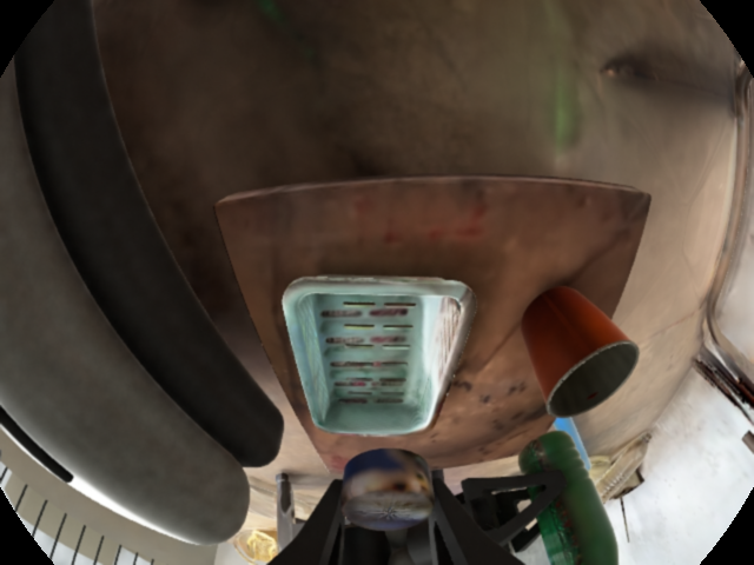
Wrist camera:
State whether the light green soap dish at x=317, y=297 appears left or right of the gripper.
It's left for the light green soap dish at x=317, y=297.
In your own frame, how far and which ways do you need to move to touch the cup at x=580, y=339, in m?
Move the gripper 0.100m to the right, 0.030m up and 0.049m forward.
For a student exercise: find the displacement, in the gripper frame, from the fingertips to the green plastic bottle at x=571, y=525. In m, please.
0.129m to the right, 0.099m down and 0.011m forward from the fingertips.
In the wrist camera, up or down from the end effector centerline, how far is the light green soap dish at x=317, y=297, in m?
It's 0.040m up.
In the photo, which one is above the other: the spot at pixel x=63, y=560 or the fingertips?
The fingertips appear above the spot at pixel x=63, y=560 in the photo.
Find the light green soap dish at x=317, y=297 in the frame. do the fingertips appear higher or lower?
The fingertips are lower in the frame.
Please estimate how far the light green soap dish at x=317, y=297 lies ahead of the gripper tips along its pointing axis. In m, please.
Approximately 0.095m.
